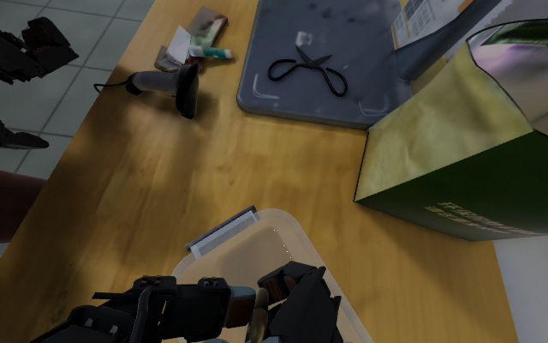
(1) I want to know how far the large scissors at [312, 65] is from the camera. Reply in plain English.
Solution: From the lens, the large scissors at [312, 65] is about 41.7 centimeters away.
(2) Judging by depth only, is the handheld scanner at [172, 86] nearer to the viewer than the spot at pixel [409, 25]? (yes/no)
Solution: Yes.
(3) Next, the distance between the handheld scanner at [172, 86] and the spot at pixel [427, 183]. Reply in plain English.
Solution: The distance separating the handheld scanner at [172, 86] and the spot at pixel [427, 183] is roughly 45.8 centimeters.
(4) What's the range from the camera to the spot at pixel [535, 76]? Reply in plain English.
Solution: In this image, the depth of the spot at pixel [535, 76] is roughly 20.3 centimeters.
(5) I'm trying to figure out if the spot at pixel [437, 76] or the spot at pixel [521, 160] is closer to the camera. Which? Reply in plain English.
Solution: Of the spot at pixel [437, 76] and the spot at pixel [521, 160], nearest the camera position is the spot at pixel [521, 160].
